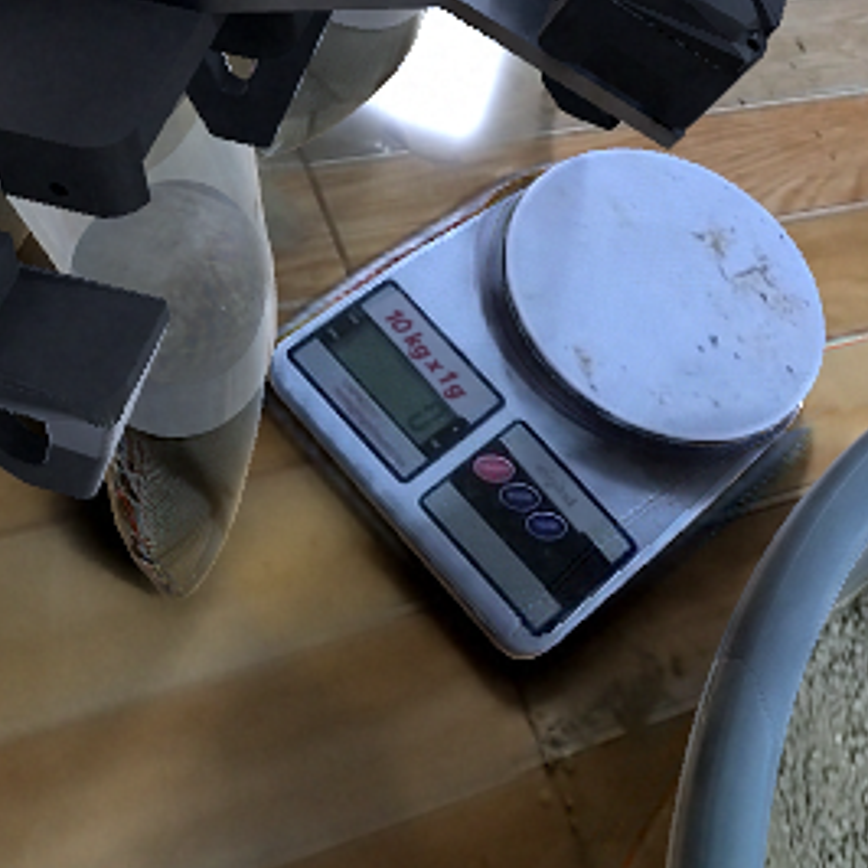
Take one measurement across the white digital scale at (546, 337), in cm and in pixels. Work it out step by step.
Actual span ≈ 14.6 cm
Opposite edges: (457, 227), (701, 509)
Span in pixels = sqrt((701 - 457)^2 + (509 - 227)^2) = 373 px
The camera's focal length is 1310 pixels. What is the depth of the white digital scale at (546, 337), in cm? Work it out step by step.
Distance from the camera = focal length * actual span / span in pixels = 1310 * 14.6 / 373 = 51.3 cm
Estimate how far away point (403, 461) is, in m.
0.471
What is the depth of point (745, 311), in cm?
52.2
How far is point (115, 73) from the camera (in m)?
0.167
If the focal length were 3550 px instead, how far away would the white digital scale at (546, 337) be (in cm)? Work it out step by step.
Distance from the camera = focal length * actual span / span in pixels = 3550 * 14.6 / 373 = 139.0 cm
